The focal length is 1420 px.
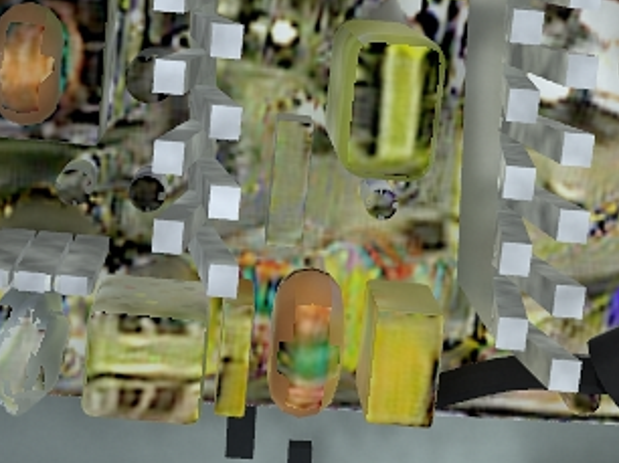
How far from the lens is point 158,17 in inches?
9.19

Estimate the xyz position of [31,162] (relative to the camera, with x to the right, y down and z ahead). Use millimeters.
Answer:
(-47, -12, 238)

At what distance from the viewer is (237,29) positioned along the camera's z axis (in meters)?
0.176

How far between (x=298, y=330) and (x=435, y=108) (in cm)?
4.4

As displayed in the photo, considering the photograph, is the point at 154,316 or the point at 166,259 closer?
the point at 154,316

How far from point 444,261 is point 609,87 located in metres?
0.040

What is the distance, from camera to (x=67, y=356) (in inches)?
9.65

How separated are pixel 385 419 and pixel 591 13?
7.5cm

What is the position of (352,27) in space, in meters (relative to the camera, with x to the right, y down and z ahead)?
(0.007, -0.032, 0.219)

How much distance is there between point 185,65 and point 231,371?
0.068 metres

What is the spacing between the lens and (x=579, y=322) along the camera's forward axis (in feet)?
0.815

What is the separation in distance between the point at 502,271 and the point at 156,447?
9.0cm

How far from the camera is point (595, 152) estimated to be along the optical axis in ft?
0.795

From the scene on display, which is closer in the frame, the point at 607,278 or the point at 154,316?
the point at 154,316

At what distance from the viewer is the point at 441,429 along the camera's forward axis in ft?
0.834

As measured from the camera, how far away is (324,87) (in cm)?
23.8

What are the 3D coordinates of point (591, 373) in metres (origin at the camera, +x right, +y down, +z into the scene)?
(0.042, 0.021, 0.216)

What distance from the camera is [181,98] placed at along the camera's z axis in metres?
0.237

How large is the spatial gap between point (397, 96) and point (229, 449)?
83 millimetres

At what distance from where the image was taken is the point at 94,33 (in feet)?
0.714
